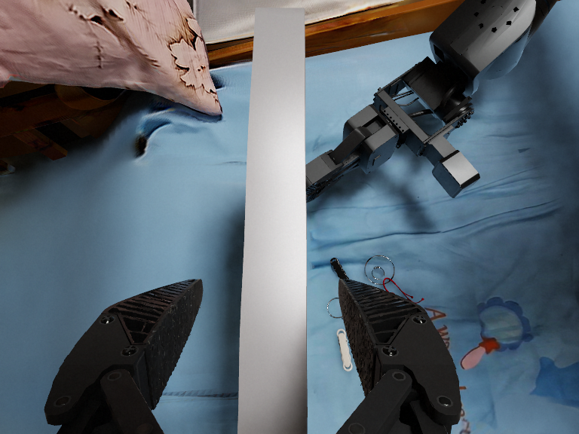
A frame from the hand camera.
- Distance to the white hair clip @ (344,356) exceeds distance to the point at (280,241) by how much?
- by 29.3 cm
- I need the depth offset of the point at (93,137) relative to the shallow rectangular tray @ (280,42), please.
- Looks like 62.0 cm.
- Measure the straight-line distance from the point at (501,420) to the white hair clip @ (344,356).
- It's about 20.2 cm.
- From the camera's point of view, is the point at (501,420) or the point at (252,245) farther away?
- Probably the point at (501,420).
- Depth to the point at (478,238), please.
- It's 54.8 cm away.
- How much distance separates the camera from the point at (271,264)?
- It's 23.9 cm away.
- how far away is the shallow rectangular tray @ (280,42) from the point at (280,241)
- I get 15.1 cm.
